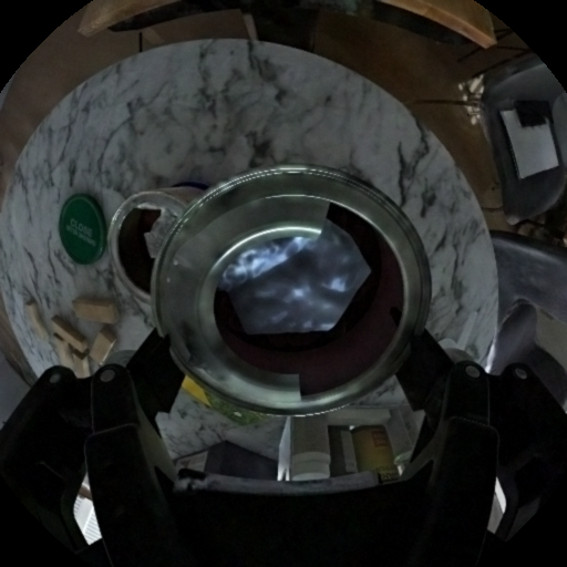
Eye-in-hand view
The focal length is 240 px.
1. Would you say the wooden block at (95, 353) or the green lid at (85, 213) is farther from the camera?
The wooden block
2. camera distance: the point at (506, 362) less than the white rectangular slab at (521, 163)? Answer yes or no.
No
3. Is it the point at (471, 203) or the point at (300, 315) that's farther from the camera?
The point at (471, 203)
